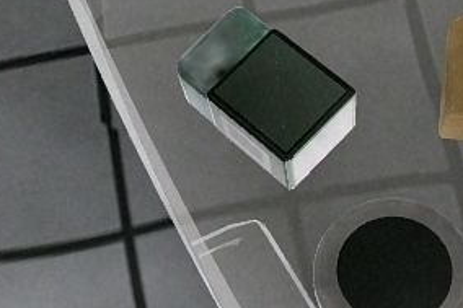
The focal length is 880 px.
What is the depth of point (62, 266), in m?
0.201
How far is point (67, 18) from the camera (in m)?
0.222
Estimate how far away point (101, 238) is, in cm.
20.1
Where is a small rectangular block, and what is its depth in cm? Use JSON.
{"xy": [242, 85], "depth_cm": 16.9}
